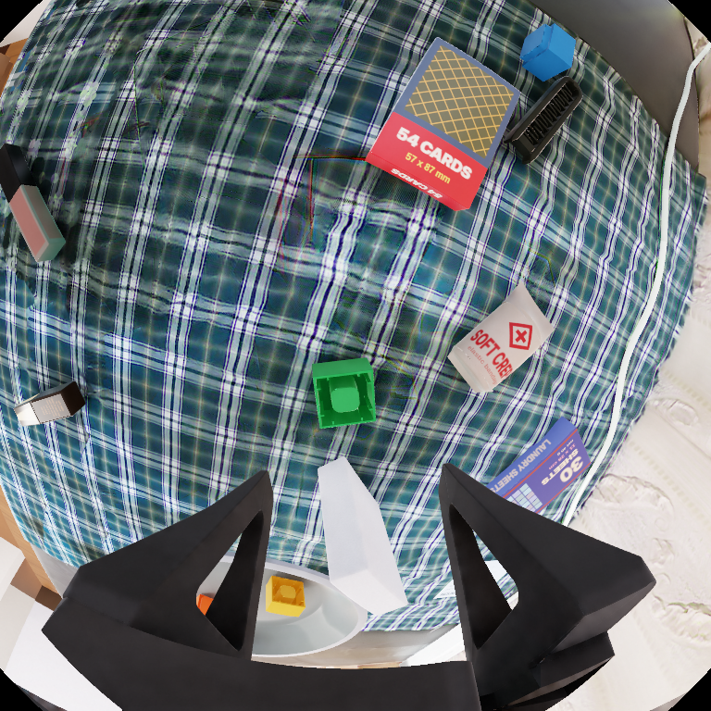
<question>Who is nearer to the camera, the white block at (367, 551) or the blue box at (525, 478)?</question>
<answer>The nearer one is the white block.</answer>
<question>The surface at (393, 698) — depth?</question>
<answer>That's 2.5 cm.</answer>
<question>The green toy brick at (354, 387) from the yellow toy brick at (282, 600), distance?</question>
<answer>Roughly 21.9 cm in a straight line.</answer>
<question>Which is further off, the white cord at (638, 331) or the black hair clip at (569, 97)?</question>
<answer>The white cord, I'd say.</answer>
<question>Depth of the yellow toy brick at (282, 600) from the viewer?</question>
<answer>Roughly 22.8 cm.</answer>
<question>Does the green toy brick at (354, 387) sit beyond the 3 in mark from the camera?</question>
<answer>yep</answer>
